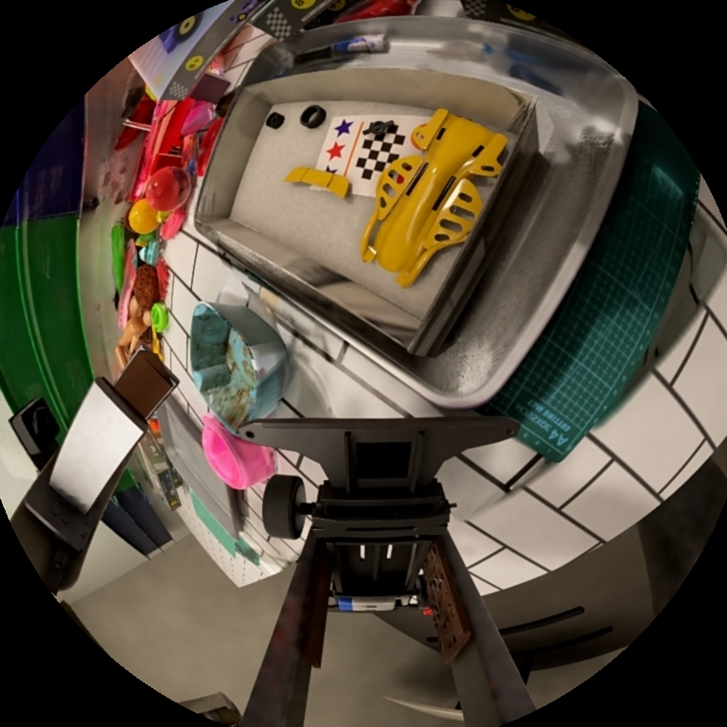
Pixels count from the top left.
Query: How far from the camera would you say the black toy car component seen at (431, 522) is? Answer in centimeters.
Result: approximately 6.5 cm
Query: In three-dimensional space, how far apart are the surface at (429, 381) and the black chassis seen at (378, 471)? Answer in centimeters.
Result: approximately 7.2 cm
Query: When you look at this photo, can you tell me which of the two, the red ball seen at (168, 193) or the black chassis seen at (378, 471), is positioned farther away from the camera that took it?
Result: the red ball
